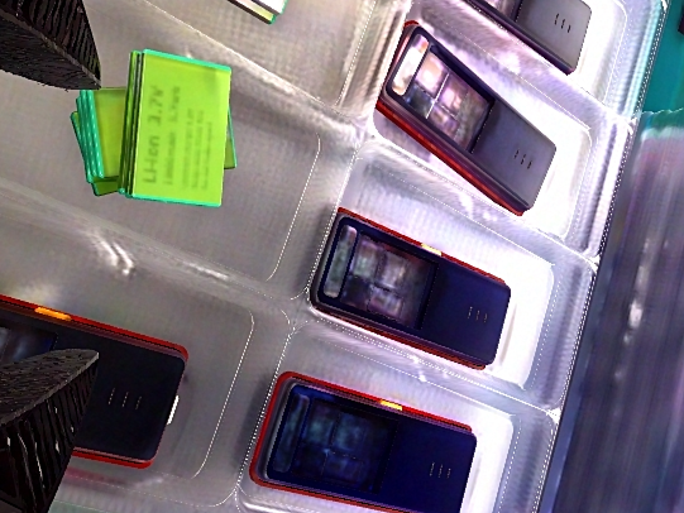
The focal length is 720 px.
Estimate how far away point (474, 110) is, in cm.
39.6
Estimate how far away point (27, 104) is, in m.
0.286
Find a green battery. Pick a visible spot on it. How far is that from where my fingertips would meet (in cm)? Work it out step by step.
Where the fingertips would meet: pixel (95, 220), depth: about 19.3 cm
Green battery: pixel (171, 118), depth: about 27.5 cm
Ahead = object depth - fingertip depth = 27.5 - 19.3 = 8.2 cm
Right of the fingertips: about -0.3 cm
Down from the fingertips: about -4.1 cm
Straight-line distance = sqrt(ahead^2 + right^2 + down^2) = sqrt(8.2^2 + (-0.3)^2 + (-4.1)^2) = 9.2 cm
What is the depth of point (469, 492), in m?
0.395
